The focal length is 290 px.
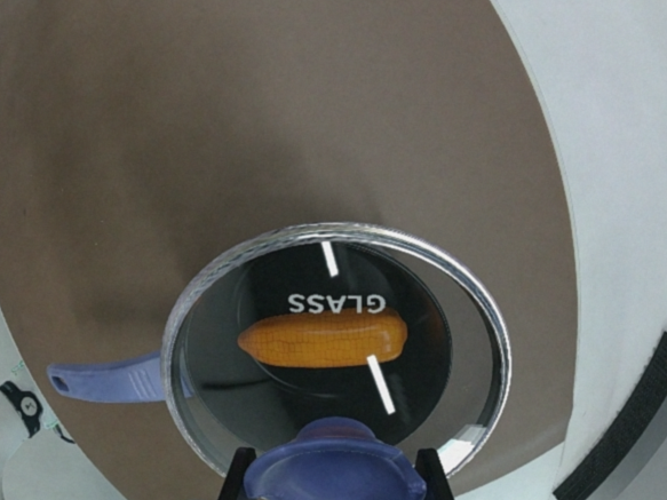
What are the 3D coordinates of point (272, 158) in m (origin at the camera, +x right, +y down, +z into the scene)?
(-0.048, -0.073, 0.223)

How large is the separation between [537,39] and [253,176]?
320 mm

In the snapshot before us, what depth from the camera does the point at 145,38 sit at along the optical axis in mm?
198

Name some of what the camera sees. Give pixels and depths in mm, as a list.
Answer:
- clear glass lid (350, 395): 97 mm
- blue pot (139, 387): 167 mm
- dark grey box (617, 427): 276 mm

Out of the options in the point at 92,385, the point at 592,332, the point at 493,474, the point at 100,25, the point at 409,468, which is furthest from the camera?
the point at 493,474

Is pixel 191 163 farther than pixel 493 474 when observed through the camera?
No

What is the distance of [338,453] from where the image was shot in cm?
8.2

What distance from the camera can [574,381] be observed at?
0.878 feet

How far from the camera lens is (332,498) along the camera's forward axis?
0.085 meters

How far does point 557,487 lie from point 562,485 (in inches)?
0.48

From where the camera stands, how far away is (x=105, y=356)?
0.848 ft

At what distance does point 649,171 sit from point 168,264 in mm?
584

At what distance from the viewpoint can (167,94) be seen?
0.211m

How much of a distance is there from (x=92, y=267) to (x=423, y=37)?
0.395 meters

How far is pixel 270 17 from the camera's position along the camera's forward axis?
199mm

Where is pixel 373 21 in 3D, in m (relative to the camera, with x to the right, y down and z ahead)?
(0.034, -0.199, 0.200)

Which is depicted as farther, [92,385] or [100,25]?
[100,25]

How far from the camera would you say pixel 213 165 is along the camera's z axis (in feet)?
0.732
